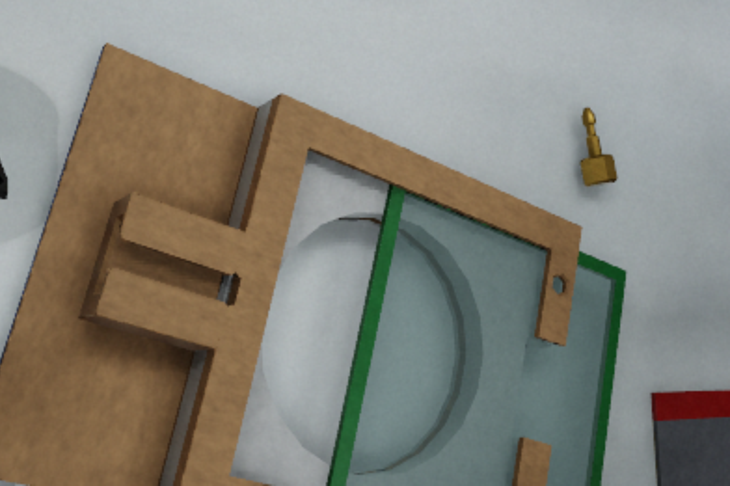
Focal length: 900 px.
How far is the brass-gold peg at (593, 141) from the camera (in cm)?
42.7
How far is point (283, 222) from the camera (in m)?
0.309
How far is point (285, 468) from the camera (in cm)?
30.3
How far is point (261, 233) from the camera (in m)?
0.304
